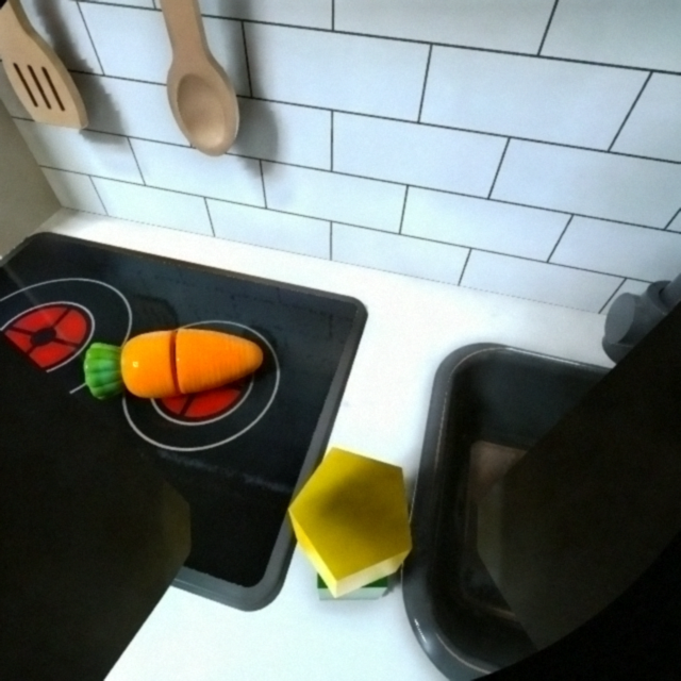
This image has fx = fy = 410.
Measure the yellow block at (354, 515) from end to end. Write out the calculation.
True span: about 4.7 cm
Edges: (327, 454), (381, 577)
Span in the image = sqrt((381 - 327)^2 + (577 - 454)^2) = 134 px
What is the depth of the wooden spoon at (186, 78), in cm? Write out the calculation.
True span: about 3.1 cm
Edges: (166, 85), (222, 67)
Span in the image = sqrt((222 - 166)^2 + (85 - 67)^2) = 59 px
Depth = focal length * true span / span in the image = 410 * 3.1 / 59 = 21.5 cm
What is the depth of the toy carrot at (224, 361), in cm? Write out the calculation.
True span: about 4.7 cm
Edges: (174, 361), (261, 361)
Span in the image = 261 - 174 = 87 px
Depth = focal length * true span / span in the image = 410 * 4.7 / 87 = 22.1 cm
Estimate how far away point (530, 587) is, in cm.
7.0
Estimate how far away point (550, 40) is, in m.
0.184
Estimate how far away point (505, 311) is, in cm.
29.0
